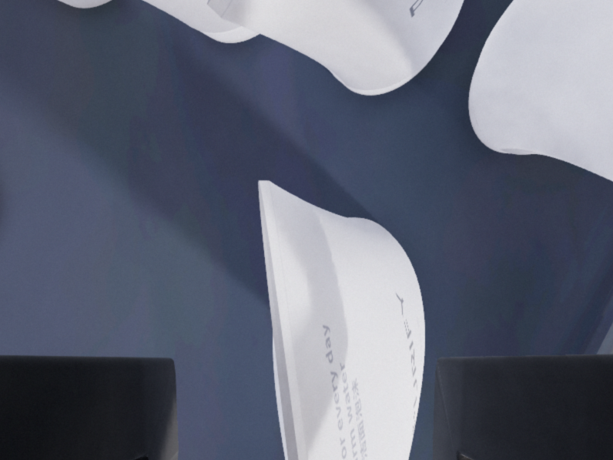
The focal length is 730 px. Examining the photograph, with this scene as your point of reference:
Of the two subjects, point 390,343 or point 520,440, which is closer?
point 520,440

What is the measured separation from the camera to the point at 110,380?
0.06 m

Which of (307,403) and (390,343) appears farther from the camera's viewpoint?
(390,343)

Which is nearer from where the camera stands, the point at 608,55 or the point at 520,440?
the point at 520,440

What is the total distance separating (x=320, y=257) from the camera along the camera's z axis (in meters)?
0.10

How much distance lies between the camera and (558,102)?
11.5cm

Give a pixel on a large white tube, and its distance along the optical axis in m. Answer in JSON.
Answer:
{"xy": [324, 381], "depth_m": 0.096}

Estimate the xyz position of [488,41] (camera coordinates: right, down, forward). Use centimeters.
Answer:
(5.0, -5.1, 19.9)

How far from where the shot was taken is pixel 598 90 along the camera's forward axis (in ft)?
0.33

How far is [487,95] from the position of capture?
181mm

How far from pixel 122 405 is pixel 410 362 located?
8.9 cm

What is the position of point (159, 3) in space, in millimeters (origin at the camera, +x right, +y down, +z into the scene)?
(-36, -55, 178)

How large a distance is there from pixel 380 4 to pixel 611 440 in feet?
0.34

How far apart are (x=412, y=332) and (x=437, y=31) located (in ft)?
0.25

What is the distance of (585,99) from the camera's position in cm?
10.3

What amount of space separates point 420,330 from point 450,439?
3.65 inches

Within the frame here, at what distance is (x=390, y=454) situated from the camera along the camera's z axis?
12.2cm

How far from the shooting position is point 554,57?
0.12m
